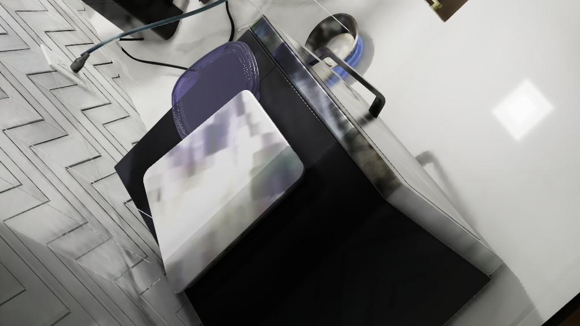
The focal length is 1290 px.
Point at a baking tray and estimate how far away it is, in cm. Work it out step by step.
Pixel: (238, 148)
Edge pixels: (157, 238), (282, 134)
Span in pixels = sqrt((282 - 157)**2 + (238 - 134)**2) = 163 px
Actual span ~ 26.9 cm
Distance from the camera = focal length * actual span / span in pixels = 1290 * 26.9 / 163 = 212.9 cm
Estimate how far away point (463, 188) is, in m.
2.23
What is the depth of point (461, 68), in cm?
234.9
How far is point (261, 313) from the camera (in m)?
1.92
